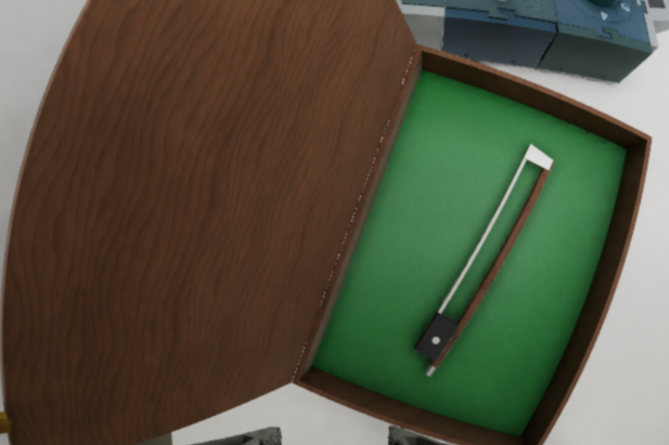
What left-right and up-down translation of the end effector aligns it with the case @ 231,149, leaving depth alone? Shift it 4.2 centimetres left and 11.1 centimetres up.
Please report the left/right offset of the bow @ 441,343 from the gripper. From here, 7.5 centimetres right.
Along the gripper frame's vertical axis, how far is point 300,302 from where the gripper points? Moving 3.3 centimetres up aligns it.
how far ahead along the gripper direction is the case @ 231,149 Looks like 1.6 centimetres.
